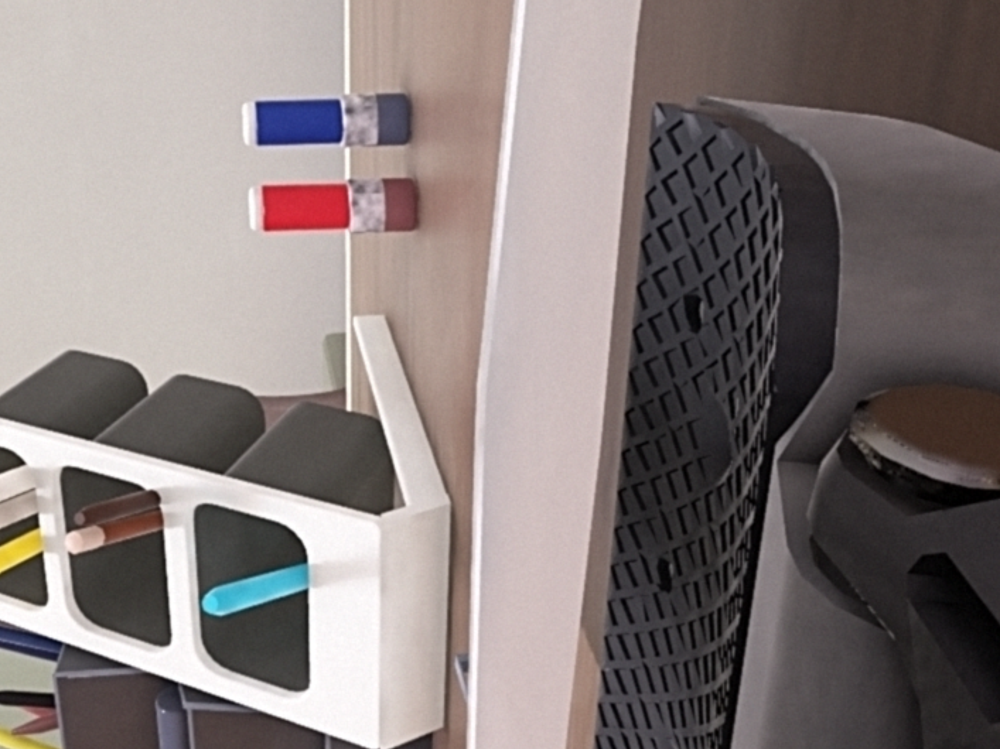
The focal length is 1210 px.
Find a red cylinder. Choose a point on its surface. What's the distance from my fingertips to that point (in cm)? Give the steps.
Where the fingertips would meet: at (299, 373), depth ≈ 10.1 cm
Red cylinder: at (369, 204), depth ≈ 46.9 cm
Forward = object depth - fingertip depth = 46.9 - 10.1 = 36.8 cm
Right of the fingertips ≈ 0.7 cm
Down from the fingertips ≈ -3.7 cm
Straight-line distance = sqrt(forward^2 + right^2 + down^2) = sqrt(36.8^2 + 0.7^2 + (-3.7)^2) = 37.0 cm
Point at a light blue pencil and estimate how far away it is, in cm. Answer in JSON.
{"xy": [265, 590], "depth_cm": 40.9}
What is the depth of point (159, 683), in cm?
51.8
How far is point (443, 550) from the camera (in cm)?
44.1
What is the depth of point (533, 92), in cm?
8.8
